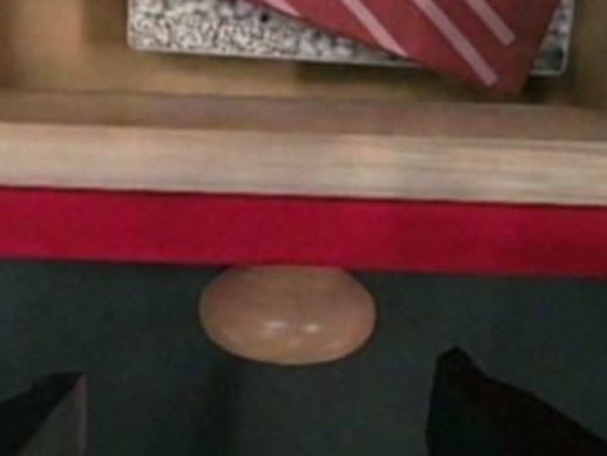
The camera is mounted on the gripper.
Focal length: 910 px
Range to the spot at [592, 171]?
1) 0.08 m
2) 0.04 m
3) 0.01 m
4) 0.02 m
1
Range to the spot at [306, 172]?
1) 0.13 m
2) 0.22 m
3) 0.36 m
4) 0.08 m
4
Range to the spot at [388, 327]?
1) 0.18 m
2) 0.12 m
1
